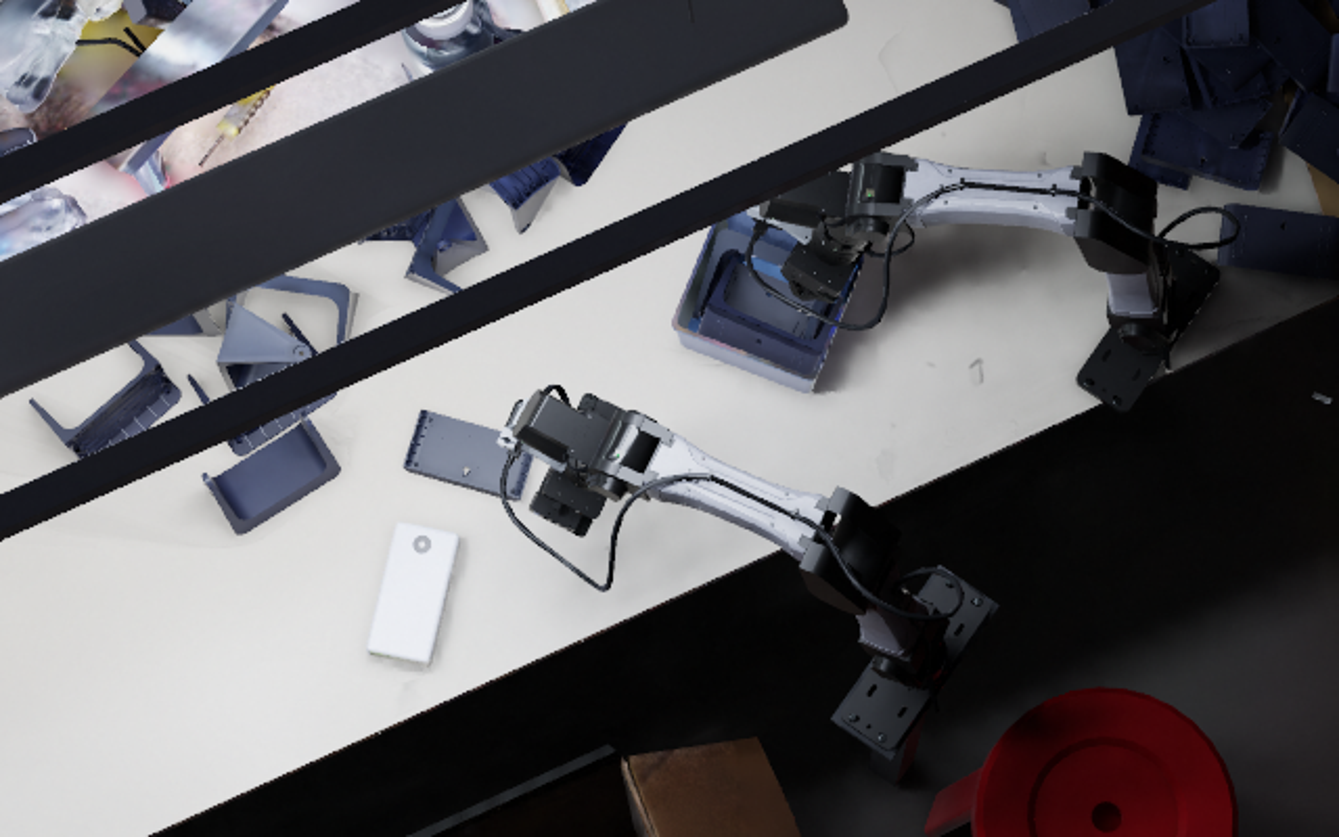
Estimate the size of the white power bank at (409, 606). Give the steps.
True size: about 15.2 cm
Edges: (397, 660), (429, 527)
Size in pixels = sqrt((429 - 397)^2 + (660 - 527)^2) = 137 px
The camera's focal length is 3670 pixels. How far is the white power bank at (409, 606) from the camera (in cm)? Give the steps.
Distance from the camera = focal length * true size / size in pixels = 3670 * 15.2 / 137 = 407.2 cm
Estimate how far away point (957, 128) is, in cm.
417.0
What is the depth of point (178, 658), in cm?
404.1
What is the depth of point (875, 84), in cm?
418.5
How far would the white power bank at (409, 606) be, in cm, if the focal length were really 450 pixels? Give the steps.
Distance from the camera = focal length * true size / size in pixels = 450 * 15.2 / 137 = 49.9 cm
